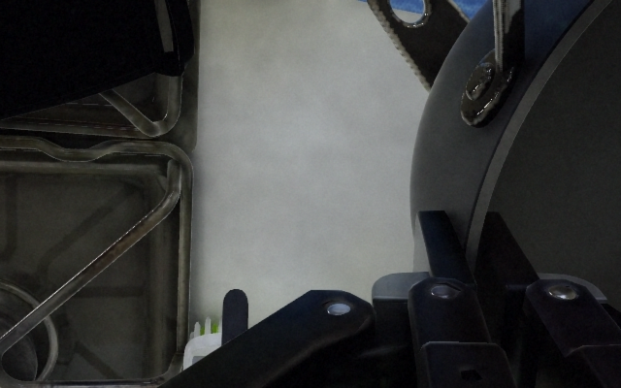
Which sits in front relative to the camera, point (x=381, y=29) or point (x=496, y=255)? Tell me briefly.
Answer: That would be point (x=496, y=255).
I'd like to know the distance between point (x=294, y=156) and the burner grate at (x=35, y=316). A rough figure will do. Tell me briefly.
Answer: Roughly 0.15 m in a straight line.
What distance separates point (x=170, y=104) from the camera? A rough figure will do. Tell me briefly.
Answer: That's 0.35 m.
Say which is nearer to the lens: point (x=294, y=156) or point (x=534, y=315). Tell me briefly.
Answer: That's point (x=534, y=315).
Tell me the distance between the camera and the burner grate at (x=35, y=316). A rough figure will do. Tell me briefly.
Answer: 0.34 m.
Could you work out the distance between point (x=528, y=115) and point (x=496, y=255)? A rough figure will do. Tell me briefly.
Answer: Estimated: 0.09 m.
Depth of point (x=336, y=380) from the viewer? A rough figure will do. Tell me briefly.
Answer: Point (x=336, y=380) sits about 0.12 m away.
